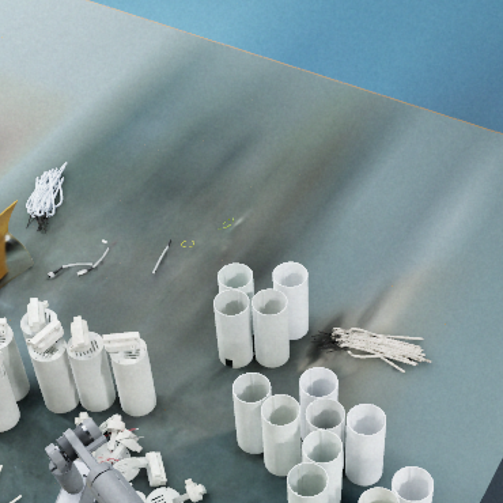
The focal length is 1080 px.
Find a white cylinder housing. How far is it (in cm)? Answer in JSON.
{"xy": [268, 318], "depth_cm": 249.5}
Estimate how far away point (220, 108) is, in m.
3.323
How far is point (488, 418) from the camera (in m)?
2.517
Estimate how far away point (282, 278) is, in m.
2.632
